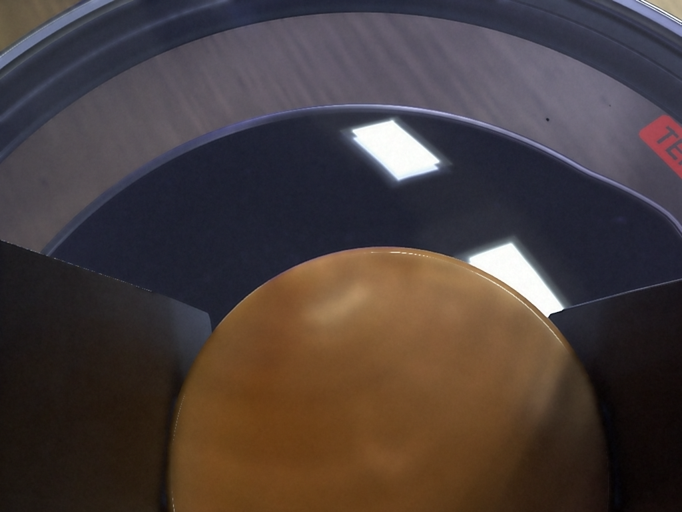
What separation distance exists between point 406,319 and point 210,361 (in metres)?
0.016

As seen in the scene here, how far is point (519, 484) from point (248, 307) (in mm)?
26

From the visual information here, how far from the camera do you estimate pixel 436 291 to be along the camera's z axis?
2.57 inches

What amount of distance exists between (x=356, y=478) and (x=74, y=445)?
0.025 meters

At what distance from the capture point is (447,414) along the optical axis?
6.3 cm

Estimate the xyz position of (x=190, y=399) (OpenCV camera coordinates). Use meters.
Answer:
(-0.012, 0.012, 0.063)

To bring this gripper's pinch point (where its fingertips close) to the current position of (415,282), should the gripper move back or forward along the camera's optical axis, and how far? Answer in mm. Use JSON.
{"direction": "back", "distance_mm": 18}

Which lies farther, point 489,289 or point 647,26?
point 647,26

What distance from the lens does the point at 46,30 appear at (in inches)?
4.85

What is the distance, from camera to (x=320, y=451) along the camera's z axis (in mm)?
62

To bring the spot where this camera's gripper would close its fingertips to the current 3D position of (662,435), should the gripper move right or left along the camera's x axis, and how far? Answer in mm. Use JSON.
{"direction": "right", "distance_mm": 19}

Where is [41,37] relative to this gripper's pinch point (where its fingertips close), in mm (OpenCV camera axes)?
(-50, -45, 40)

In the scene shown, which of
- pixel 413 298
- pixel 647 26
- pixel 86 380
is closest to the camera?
pixel 86 380

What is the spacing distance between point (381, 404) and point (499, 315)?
0.012 meters

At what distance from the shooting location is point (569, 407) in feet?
0.206

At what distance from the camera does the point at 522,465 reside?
61 mm

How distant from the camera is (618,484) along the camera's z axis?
6.1 centimetres

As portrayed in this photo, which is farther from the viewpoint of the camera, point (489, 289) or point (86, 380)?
point (489, 289)

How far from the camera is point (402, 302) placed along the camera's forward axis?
6.5 centimetres

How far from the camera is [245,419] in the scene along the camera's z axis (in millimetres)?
63

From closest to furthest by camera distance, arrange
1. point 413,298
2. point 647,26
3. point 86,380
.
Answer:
point 86,380
point 413,298
point 647,26

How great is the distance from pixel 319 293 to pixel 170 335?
0.013 metres

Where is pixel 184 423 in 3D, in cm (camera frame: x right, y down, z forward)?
(-1.3, 1.3, 6.3)

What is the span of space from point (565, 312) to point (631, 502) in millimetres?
20

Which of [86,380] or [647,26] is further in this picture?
[647,26]

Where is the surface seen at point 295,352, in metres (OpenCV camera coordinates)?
(-0.004, 0.008, 0.064)

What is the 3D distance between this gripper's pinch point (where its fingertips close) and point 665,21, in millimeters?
79
